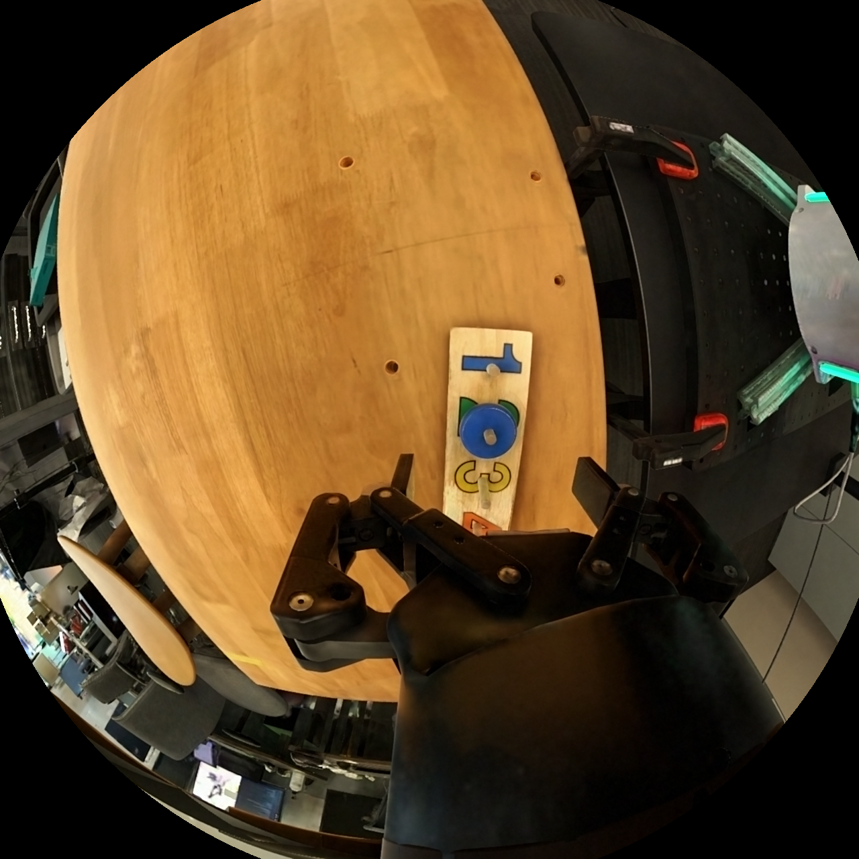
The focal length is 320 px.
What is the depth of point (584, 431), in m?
0.224
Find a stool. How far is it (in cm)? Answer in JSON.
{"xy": [156, 641], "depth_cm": 37.9}
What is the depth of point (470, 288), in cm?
19.4
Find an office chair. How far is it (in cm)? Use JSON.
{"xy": [221, 680], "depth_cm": 88.3}
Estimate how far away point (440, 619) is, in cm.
6.4
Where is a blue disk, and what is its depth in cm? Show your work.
Pixel: (474, 445)
Opposite edges: (459, 430), (517, 430)
Apparent size = 517 - 459 = 58 px
Physical size ≈ 3.8 cm
Depth = focal length · physical size / apparent size = 320 · 3.8 / 58 = 21.0 cm
